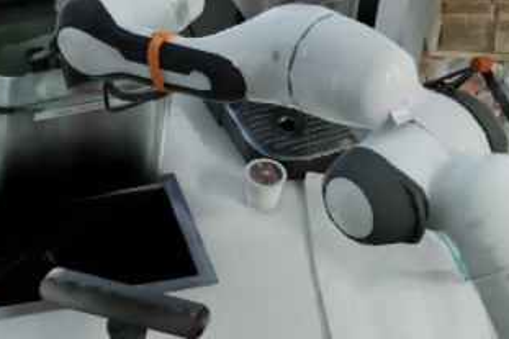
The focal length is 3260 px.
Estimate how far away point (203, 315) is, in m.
3.292
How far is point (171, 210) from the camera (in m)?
3.892
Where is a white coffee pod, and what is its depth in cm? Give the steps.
Pixel: (265, 192)
Opposite edges: (265, 158), (265, 209)
Apparent size = 209 - 158 = 51 px
Real size ≈ 6.0 cm
Depth = focal length × real size / apparent size = 3260 × 6.0 / 51 = 383.5 cm
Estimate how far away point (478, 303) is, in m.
3.805
